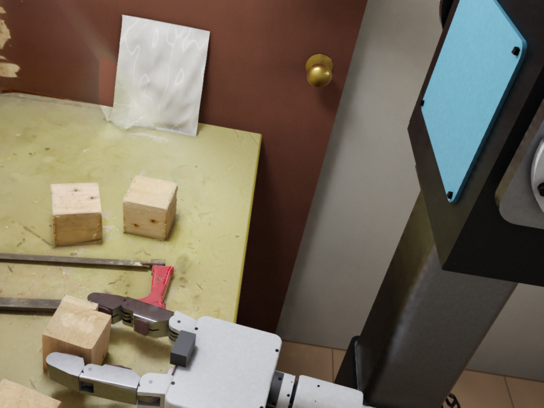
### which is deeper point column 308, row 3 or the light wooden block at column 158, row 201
point column 308, row 3

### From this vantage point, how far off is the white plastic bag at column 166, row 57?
126 cm

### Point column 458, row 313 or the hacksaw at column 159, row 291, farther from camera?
the hacksaw at column 159, row 291

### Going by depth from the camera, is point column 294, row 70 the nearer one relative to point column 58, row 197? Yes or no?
no

